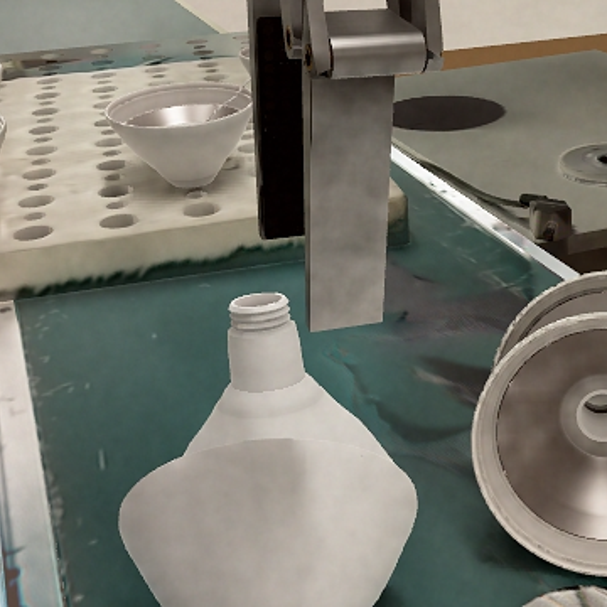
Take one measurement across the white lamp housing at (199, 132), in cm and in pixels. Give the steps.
Real size ~ 9.2 cm
Endpoints: (126, 143), (245, 126)
Size in pixels = sqrt((245 - 126)**2 + (143 - 126)**2) = 120 px
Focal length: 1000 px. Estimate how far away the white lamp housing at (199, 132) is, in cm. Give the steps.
Distance from the camera = focal length * real size / size in pixels = 1000 * 9.2 / 120 = 76.7 cm
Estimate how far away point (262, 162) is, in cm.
32.0
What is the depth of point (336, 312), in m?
0.28
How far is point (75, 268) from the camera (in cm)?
72.6
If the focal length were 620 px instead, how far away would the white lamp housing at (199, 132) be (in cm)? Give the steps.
Distance from the camera = focal length * real size / size in pixels = 620 * 9.2 / 120 = 47.5 cm
